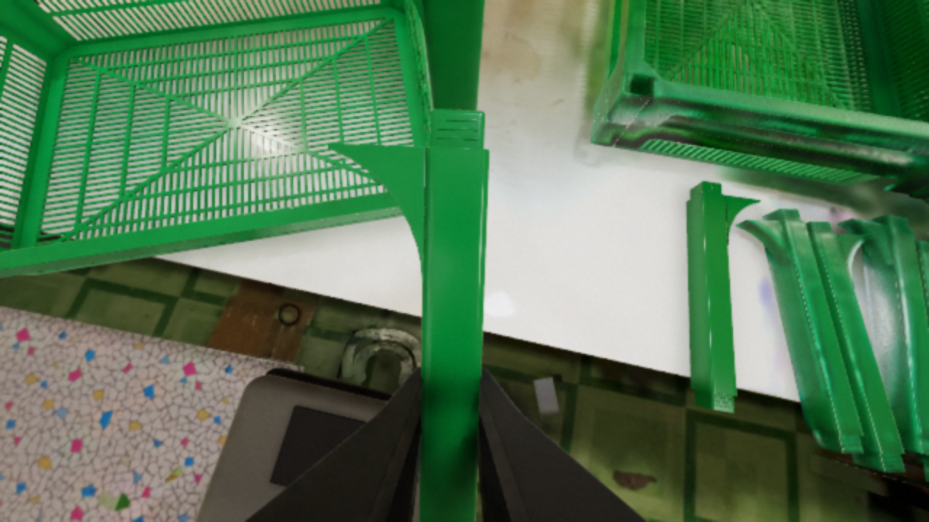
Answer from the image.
In its own frame, the gripper should go toward the green plastic basket at 41,257 by 0.253 m to the left and 0.011 m up.
From the fingertips, the distance to the green post at 835,286 comes to 0.302 m.
Relative to the camera, the green plastic basket at 41,257 sits at a depth of 0.195 m.
